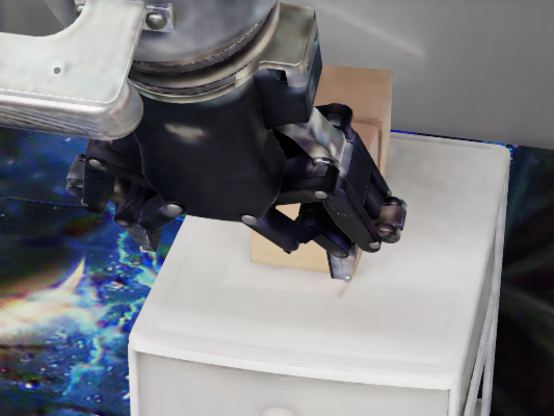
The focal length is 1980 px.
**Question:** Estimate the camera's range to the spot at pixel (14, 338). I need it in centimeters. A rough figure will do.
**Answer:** approx. 133 cm

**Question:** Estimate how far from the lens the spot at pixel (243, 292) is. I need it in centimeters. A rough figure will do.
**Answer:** approx. 103 cm

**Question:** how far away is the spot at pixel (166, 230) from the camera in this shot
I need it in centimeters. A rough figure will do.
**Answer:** approx. 145 cm

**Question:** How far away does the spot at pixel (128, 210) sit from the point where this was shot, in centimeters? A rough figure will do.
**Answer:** approx. 86 cm

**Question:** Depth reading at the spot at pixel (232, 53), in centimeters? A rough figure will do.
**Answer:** approx. 71 cm

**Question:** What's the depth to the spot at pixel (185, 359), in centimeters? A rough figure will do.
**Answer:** approx. 99 cm

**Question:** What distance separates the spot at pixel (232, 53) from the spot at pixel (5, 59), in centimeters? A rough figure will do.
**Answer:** approx. 10 cm

